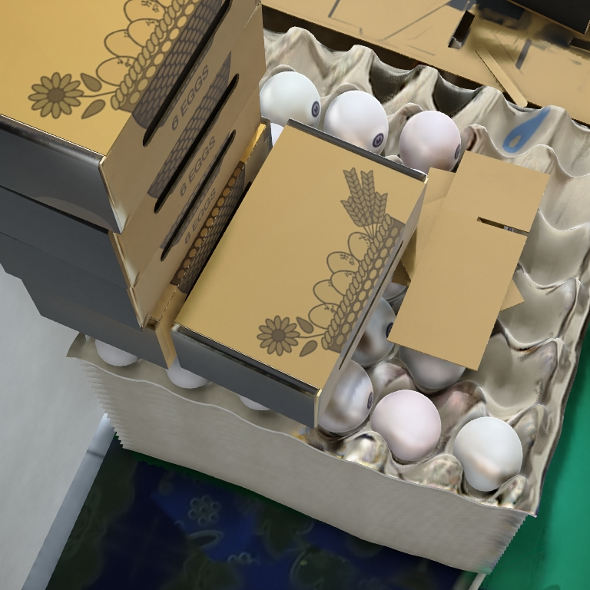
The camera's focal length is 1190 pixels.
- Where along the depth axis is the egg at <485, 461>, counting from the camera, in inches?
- 27.3 in.
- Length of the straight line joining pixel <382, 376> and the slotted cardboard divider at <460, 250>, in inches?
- 3.6 in.
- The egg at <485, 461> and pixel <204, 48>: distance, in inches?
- 11.5 in.
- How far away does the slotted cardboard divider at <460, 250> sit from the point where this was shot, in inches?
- 29.1 in.
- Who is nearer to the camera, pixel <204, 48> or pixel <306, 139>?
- Pixel <204, 48>.
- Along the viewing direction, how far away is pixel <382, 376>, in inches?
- 28.5 in.
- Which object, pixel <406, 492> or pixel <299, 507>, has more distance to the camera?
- Pixel <299, 507>.
